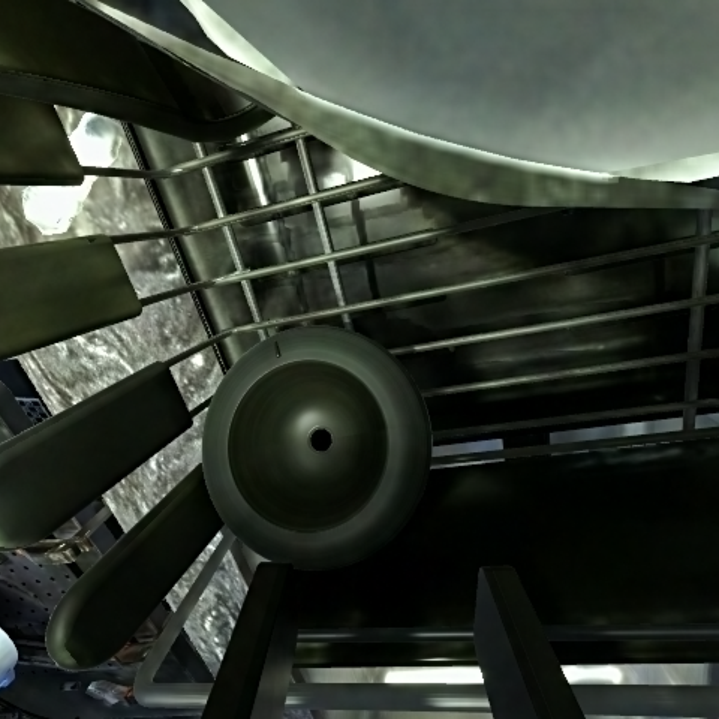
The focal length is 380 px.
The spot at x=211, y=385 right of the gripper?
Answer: nope
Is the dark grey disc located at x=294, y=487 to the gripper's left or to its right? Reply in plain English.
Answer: That's left.
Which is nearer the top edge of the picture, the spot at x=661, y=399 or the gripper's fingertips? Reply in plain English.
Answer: The spot at x=661, y=399 is nearer the top of the picture than the gripper's fingertips.
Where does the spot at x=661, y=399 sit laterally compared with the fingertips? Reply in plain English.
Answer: 5.9 inches right to line up with the spot at x=661, y=399.
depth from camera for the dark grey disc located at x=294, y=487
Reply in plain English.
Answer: Estimated at 5.8 inches.
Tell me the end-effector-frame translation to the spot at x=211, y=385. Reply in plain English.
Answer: The fingertips will meet the spot at x=211, y=385 after a gripper-frame move of 4.6 inches left, 0.6 inches down and 7.3 inches forward.
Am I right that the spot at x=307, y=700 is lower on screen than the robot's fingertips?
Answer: Yep.
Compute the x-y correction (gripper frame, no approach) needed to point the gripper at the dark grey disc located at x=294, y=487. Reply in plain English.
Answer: To center the dark grey disc located at x=294, y=487 on the tool axis, the gripper moves 1.3 inches left and 0.6 inches down.
